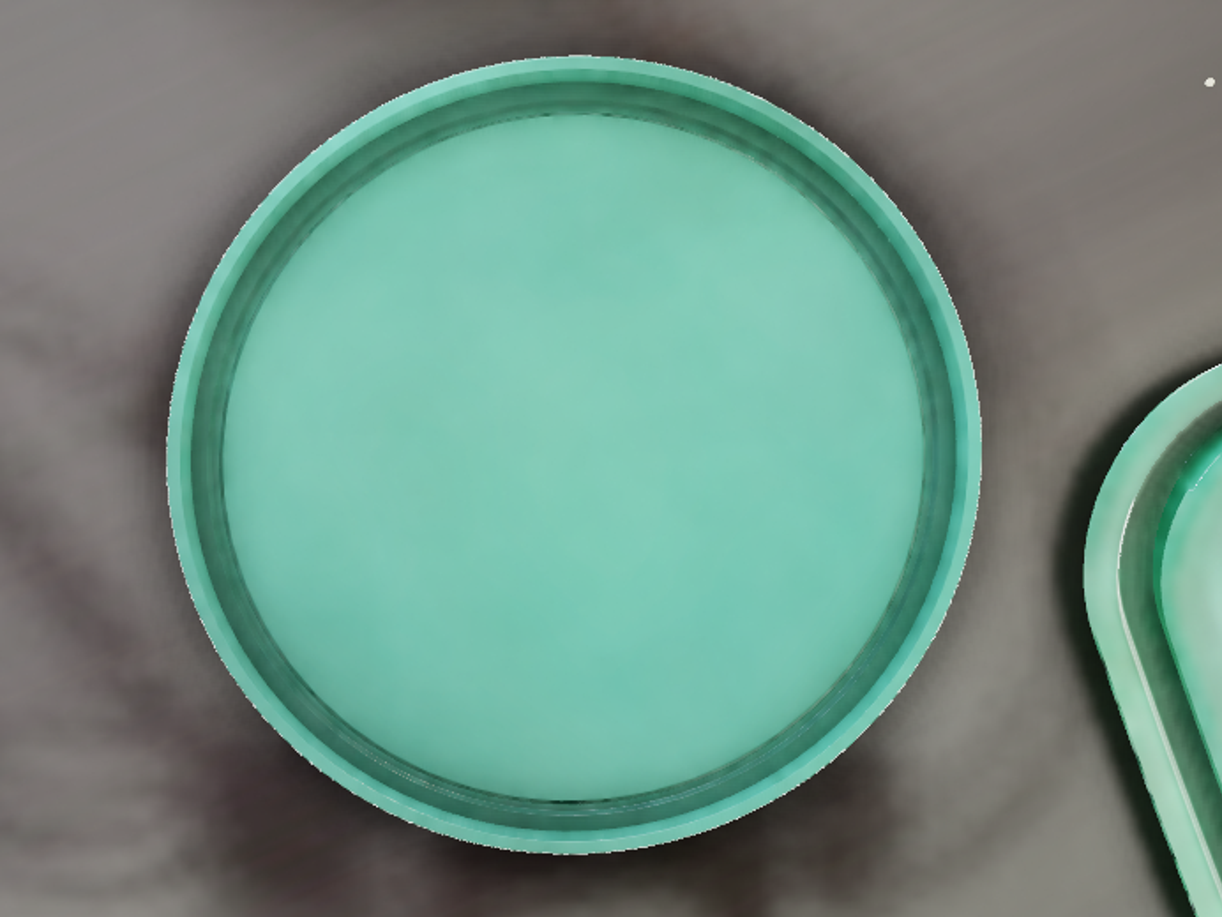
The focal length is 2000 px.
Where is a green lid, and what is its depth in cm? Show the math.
Location: (634, 499)
Endpoints: (165, 454), (981, 454)
Apparent span = 981 − 165 = 816 px
True span ≈ 8.9 cm
Depth = focal length × true span ÷ apparent span = 2000 × 8.9 ÷ 816 = 21.8 cm
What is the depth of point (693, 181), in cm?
21.6
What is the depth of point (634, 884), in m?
0.225
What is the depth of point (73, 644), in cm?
22.2
